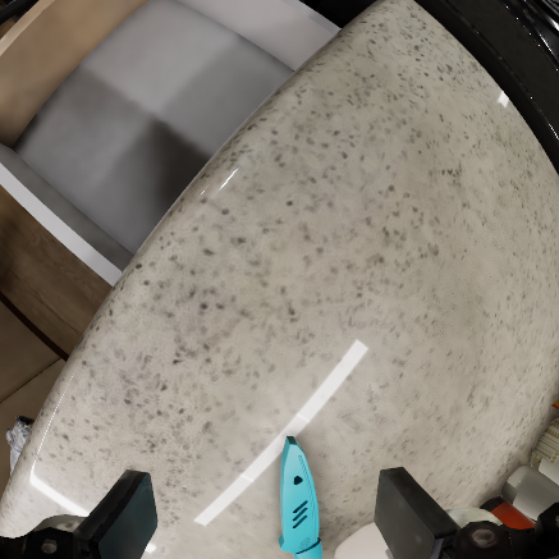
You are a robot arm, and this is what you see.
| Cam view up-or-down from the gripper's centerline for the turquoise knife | Down |
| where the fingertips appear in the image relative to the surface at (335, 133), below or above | Below |
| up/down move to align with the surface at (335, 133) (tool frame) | Up: 151 mm |
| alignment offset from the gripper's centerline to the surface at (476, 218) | Right: 134 mm, then up: 117 mm |
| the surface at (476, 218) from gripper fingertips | 190 mm |
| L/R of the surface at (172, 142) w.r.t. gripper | Left |
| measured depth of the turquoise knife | 154 mm |
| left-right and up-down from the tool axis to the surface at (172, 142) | Left: 86 mm, then up: 220 mm |
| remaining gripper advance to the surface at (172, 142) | 156 mm |
